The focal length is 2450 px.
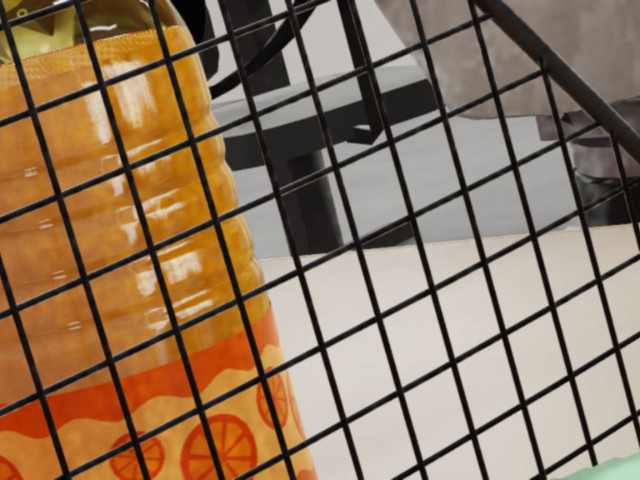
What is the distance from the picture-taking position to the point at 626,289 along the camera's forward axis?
0.70 m

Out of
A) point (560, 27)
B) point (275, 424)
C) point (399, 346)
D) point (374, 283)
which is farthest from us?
point (560, 27)

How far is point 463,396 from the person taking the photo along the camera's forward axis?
0.40 m

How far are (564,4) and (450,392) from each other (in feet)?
0.92

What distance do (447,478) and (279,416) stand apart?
0.14 metres

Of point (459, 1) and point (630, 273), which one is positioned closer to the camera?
point (630, 273)

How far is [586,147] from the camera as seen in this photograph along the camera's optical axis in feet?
3.08

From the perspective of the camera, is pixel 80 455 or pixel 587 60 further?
pixel 587 60

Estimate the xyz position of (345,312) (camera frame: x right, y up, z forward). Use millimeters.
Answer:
(8, -23, 772)

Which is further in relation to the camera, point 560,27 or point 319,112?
point 560,27

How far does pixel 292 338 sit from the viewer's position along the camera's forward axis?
0.76 m

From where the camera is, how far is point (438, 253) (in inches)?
32.61

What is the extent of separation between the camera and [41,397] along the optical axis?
13.60 inches

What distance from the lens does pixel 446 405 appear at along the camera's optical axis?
0.63 m

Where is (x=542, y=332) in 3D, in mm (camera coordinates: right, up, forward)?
(62, -25, 678)

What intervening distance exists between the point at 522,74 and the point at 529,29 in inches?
19.65

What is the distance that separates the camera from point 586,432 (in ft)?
1.38

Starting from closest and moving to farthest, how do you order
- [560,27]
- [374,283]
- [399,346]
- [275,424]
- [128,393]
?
[275,424]
[128,393]
[399,346]
[374,283]
[560,27]

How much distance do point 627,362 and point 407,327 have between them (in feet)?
0.39

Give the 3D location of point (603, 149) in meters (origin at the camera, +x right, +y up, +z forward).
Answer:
(0.108, 0.034, 0.929)

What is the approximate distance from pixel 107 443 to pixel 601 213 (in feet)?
1.80

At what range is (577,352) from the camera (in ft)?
2.12

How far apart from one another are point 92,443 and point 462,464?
173 millimetres
